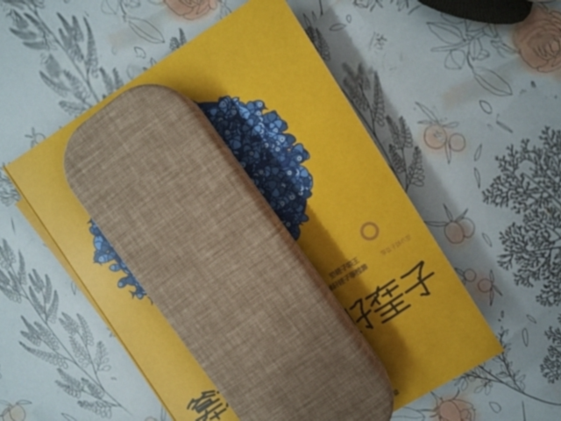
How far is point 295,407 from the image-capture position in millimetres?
176

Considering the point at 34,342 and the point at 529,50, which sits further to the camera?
the point at 34,342

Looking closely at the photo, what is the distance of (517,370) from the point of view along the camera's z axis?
0.221 meters

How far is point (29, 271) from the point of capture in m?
0.235

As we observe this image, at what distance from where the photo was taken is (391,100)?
21.4 centimetres

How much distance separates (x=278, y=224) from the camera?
175 millimetres

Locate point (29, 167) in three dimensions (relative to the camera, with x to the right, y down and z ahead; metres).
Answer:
(-0.110, -0.019, 0.198)

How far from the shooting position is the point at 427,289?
0.626ft

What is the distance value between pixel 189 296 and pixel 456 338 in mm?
115

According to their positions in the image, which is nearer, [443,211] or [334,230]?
[334,230]

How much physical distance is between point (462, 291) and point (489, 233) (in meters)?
0.043

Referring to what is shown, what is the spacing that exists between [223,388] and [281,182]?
0.087 metres

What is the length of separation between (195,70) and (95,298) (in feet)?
0.361

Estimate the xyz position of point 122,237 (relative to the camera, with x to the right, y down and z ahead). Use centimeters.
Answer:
(-6.2, 1.0, 17.6)

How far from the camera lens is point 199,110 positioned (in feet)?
0.596

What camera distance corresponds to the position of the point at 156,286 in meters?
0.176

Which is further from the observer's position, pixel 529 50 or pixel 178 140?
pixel 529 50
